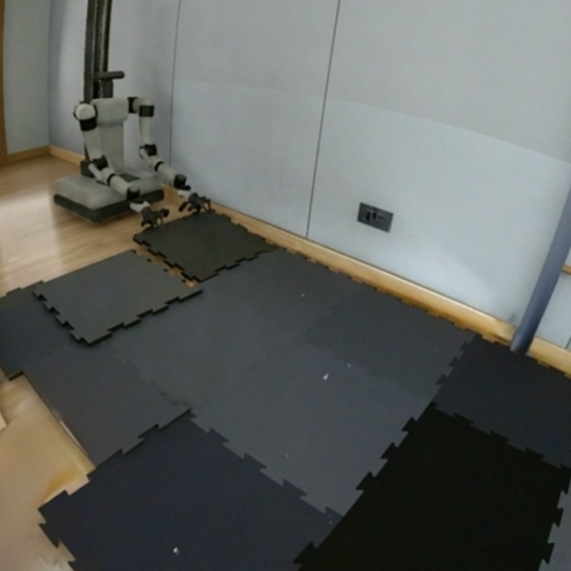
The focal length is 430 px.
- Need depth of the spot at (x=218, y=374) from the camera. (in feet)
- 3.9 feet
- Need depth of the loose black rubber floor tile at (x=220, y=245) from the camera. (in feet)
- 6.1 feet
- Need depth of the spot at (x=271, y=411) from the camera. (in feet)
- 3.6 feet
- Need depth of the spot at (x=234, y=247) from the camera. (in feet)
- 6.2 feet
